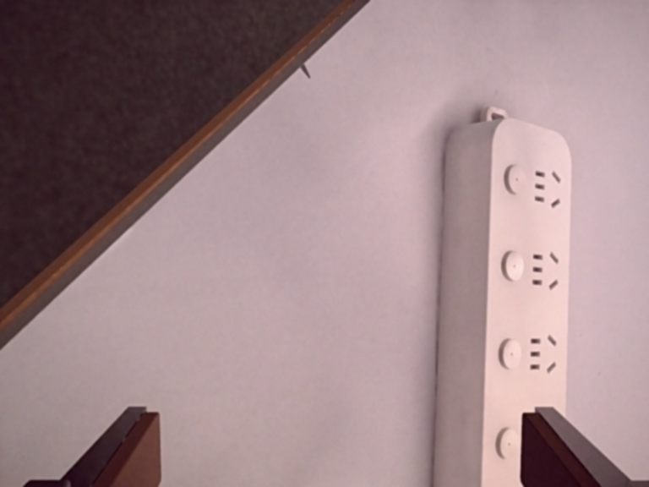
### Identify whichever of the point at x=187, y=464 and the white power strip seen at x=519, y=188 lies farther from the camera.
the white power strip seen at x=519, y=188

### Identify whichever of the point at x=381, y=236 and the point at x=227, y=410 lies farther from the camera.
the point at x=381, y=236

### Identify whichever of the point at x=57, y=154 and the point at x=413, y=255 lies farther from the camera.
the point at x=57, y=154

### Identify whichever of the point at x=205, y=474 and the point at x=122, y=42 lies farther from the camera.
the point at x=122, y=42

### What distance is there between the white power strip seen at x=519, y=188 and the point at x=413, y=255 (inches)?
2.4 inches

